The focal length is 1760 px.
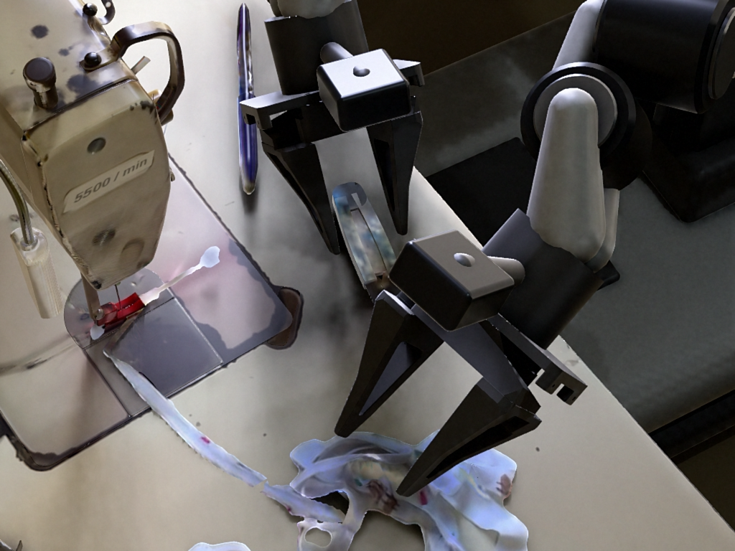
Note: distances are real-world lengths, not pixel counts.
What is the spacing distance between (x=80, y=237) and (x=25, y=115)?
0.083m

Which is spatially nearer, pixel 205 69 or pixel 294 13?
pixel 294 13

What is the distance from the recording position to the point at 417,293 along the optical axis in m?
0.790

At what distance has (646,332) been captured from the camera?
5.695 feet

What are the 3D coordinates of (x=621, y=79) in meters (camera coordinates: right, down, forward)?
(0.125, -0.096, 0.863)

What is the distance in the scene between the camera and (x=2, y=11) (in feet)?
2.942

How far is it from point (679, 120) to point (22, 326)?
2.806ft

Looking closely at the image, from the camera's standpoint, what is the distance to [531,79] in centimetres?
190.3

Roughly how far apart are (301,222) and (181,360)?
120 mm

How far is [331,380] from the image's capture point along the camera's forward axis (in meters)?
1.036

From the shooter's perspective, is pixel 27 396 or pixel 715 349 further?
pixel 715 349

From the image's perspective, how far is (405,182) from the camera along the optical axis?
105.9 centimetres

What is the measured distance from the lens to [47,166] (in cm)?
85.9

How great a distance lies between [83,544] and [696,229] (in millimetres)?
979

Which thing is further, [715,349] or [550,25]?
[550,25]

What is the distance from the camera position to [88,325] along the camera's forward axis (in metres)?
1.053

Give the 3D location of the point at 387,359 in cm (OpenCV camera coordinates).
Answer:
(1.0, 4.2, 87.9)
